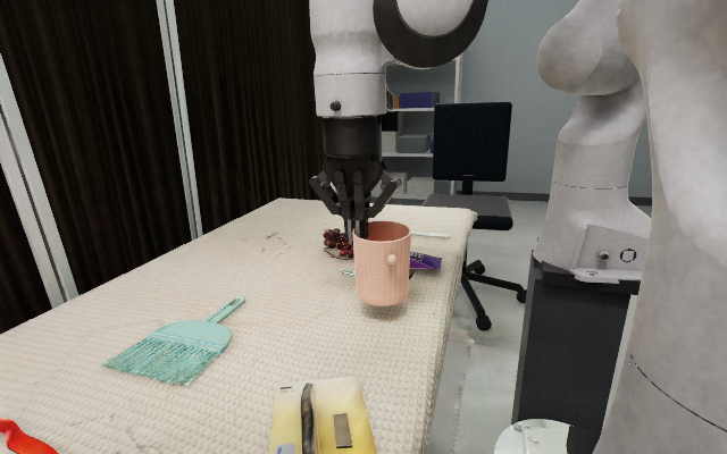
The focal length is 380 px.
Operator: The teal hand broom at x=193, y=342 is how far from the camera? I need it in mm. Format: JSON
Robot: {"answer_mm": 489}
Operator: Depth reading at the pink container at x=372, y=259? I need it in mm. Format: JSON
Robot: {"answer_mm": 493}
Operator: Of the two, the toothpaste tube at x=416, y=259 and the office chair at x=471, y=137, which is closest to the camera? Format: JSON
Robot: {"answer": "toothpaste tube"}
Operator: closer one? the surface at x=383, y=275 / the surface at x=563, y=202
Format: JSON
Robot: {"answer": "surface at x=383, y=275"}
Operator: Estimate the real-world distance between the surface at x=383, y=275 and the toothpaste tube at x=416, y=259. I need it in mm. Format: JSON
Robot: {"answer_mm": 192}
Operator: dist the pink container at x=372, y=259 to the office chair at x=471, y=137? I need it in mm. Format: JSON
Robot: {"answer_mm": 1854}
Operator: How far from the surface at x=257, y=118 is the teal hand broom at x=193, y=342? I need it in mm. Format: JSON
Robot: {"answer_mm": 957}
